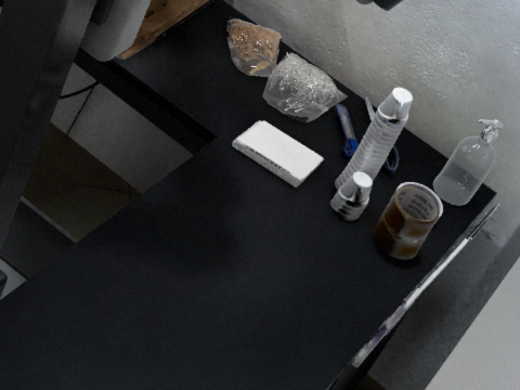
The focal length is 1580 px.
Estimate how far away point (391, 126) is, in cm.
268.9
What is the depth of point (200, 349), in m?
2.432
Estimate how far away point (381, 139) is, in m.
2.710
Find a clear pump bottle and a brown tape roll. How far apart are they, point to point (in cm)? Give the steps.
Clear pump bottle: at (469, 177), depth ~ 284.7 cm
Brown tape roll: at (401, 196), depth ~ 274.4 cm
Difference in the image plane ~ 14.2 cm
Depth difference = 284.7 - 274.4 = 10.3 cm
Straight-line distance = sqrt(difference in the image plane**2 + depth difference**2) = sqrt(14.2**2 + 10.3**2) = 17.5 cm
